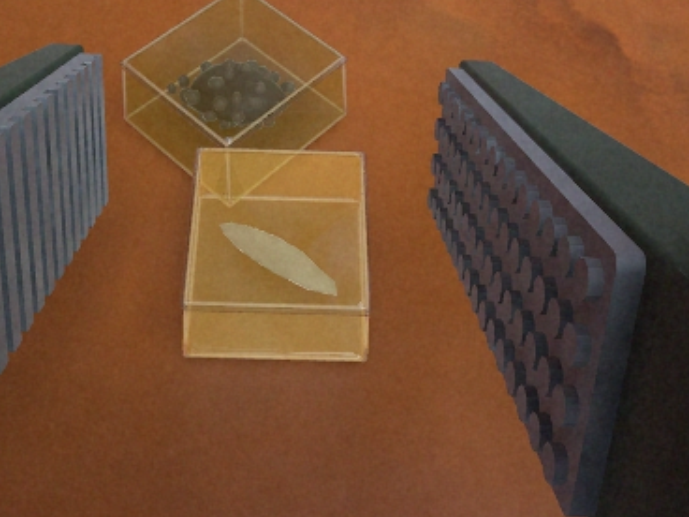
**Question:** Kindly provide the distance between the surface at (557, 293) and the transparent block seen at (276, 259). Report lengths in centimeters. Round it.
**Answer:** approx 6 centimeters

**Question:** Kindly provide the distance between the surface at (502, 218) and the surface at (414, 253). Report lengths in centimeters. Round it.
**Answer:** approx 6 centimeters

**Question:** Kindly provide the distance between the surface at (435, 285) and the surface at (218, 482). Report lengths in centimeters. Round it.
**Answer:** approx 5 centimeters

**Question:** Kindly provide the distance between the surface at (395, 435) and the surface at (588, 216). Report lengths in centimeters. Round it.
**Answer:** approx 7 centimeters

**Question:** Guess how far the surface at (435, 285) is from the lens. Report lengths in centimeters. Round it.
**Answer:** Roughly 14 centimeters.

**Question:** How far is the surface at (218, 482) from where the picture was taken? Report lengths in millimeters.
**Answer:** It's about 123 millimeters away.

